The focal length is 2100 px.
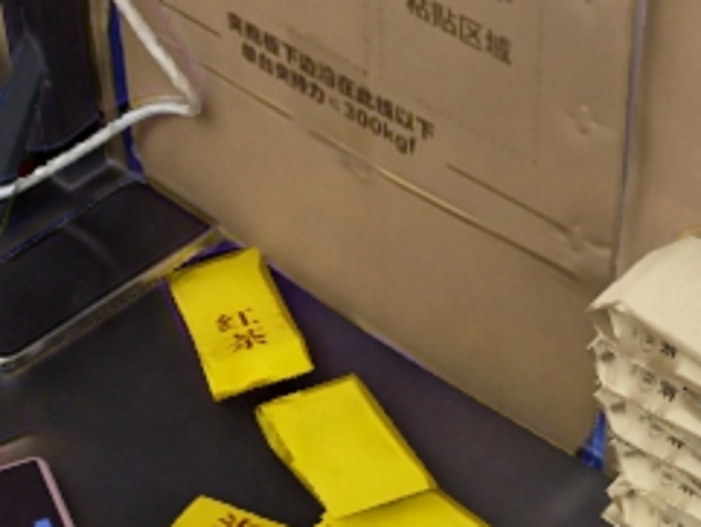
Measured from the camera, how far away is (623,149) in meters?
0.97

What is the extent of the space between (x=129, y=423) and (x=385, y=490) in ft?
0.56

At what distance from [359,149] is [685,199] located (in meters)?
0.22

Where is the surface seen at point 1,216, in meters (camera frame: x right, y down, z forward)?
(-0.208, -0.027, 1.265)

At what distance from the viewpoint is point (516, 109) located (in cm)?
101.3

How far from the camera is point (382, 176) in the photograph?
1.12 metres

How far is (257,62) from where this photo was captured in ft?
3.76

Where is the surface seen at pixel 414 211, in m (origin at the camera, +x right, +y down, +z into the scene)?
(0.034, -0.028, 1.112)

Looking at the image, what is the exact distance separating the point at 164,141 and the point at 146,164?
3.4cm

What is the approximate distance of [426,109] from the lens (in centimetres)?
106.2

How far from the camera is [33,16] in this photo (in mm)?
1222

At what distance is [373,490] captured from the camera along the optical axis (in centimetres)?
105.5

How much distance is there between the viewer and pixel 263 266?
122.3 centimetres

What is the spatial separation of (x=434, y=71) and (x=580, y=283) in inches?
5.05

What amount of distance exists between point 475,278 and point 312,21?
158mm

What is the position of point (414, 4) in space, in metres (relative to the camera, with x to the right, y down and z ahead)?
(0.031, -0.125, 1.025)

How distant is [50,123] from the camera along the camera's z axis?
4.179 ft
